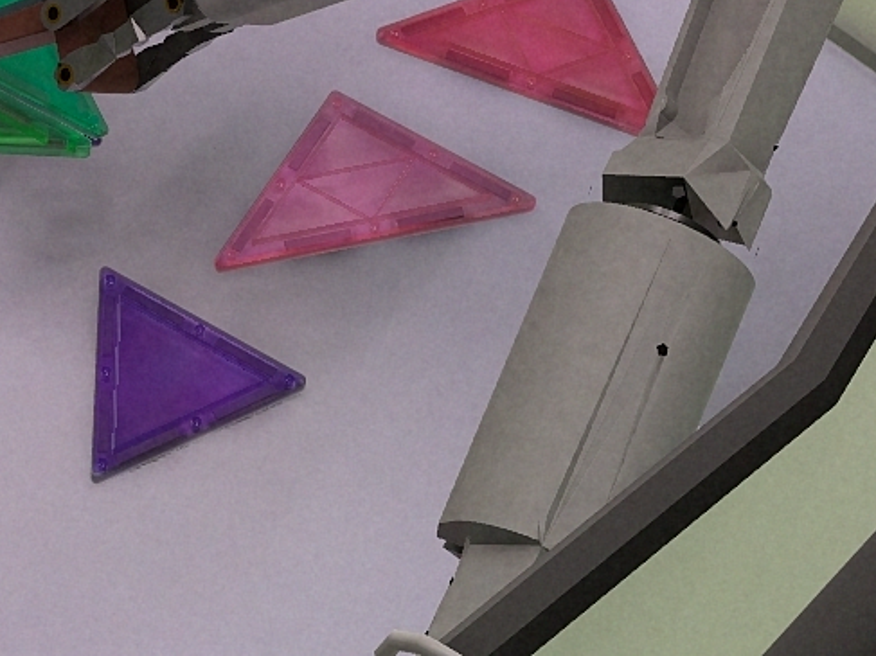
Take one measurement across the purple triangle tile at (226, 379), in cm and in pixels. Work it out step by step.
True size ≈ 6.3 cm
Opposite edges: (95, 374), (305, 383)
Size in the image = √((305 - 95)² + (383 - 374)²) = 210 px
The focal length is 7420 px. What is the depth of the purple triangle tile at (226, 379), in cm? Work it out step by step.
Depth = focal length × true size / size in the image = 7420 × 6.3 / 210 = 222.6 cm
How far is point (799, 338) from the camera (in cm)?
102.0
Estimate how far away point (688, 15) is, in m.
1.982
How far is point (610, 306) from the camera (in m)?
1.925
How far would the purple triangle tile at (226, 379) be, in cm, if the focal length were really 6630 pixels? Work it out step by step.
Depth = focal length × true size / size in the image = 6630 × 6.3 / 210 = 198.9 cm
